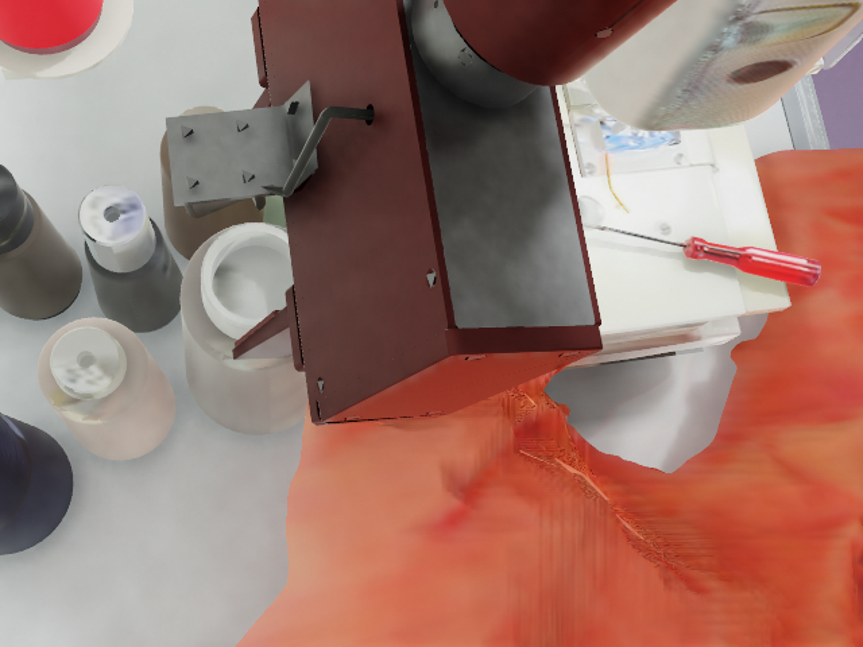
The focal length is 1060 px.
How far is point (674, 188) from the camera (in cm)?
52.0
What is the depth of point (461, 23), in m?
0.23
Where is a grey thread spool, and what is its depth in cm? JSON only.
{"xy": [113, 221], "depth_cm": 45.3}
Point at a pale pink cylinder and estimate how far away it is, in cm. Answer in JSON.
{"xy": [91, 355], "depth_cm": 44.4}
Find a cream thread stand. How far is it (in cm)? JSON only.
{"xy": [91, 53], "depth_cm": 45.6}
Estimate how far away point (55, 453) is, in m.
0.51
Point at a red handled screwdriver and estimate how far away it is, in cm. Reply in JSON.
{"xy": [734, 256], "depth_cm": 50.4}
